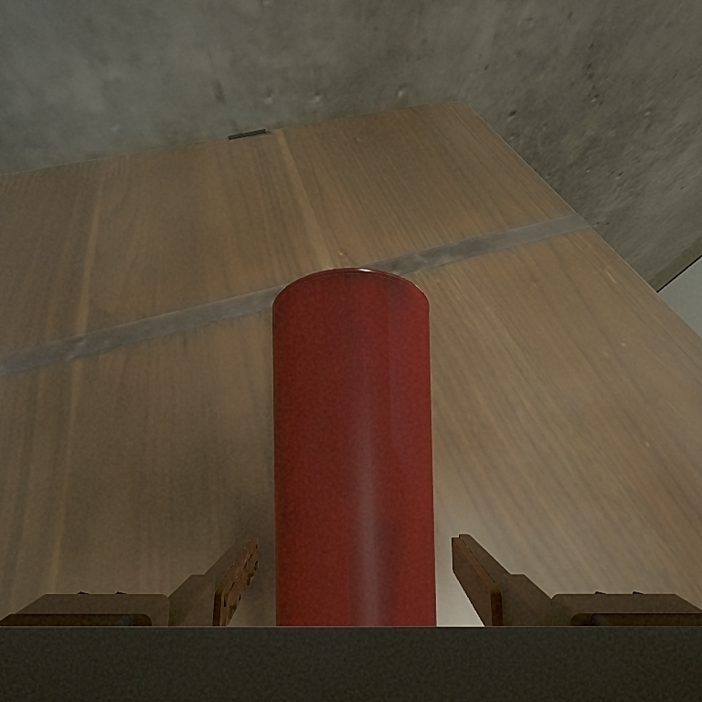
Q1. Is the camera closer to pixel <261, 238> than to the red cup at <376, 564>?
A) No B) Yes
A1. A

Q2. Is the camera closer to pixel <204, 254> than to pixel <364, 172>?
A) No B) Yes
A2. B

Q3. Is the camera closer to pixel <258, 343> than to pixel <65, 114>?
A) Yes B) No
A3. A

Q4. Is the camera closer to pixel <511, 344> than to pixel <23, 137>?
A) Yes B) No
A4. A

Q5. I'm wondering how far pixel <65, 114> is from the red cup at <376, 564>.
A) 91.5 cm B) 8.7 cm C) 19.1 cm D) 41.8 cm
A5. D

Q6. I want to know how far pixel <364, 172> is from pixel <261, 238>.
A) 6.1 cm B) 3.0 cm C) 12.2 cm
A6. C

